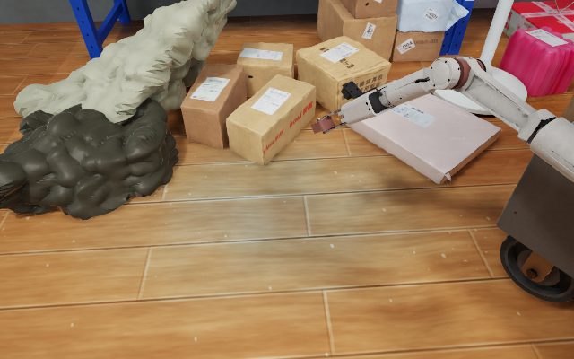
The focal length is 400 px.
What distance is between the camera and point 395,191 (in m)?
1.135

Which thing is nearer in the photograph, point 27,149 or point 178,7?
point 27,149

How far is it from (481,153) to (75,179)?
46.23 inches

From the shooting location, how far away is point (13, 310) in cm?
88.1

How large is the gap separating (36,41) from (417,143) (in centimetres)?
177.1

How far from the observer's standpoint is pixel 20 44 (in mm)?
1840

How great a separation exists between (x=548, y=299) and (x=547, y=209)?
284 millimetres

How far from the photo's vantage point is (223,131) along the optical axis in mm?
1247

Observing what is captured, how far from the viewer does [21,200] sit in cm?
104.3

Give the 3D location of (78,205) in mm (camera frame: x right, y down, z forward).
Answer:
(-545, 67, 1048)

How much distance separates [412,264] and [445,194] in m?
0.274

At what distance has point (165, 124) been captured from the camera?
116.6cm

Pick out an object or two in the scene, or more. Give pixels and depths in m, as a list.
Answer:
- long brown box [256,135]: 1.140 m
- pink wrapped pack [533,63]: 1.429 m
- dark sack [50,166]: 1.022 m
- blue storage rack [95,48]: 1.607 m

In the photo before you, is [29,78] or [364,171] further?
[29,78]

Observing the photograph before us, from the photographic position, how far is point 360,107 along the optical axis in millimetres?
712

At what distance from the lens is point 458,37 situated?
5.483ft

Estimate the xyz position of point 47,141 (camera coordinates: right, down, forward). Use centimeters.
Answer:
(-62.5, -9.9, 104.4)

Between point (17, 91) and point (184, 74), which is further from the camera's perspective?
point (17, 91)
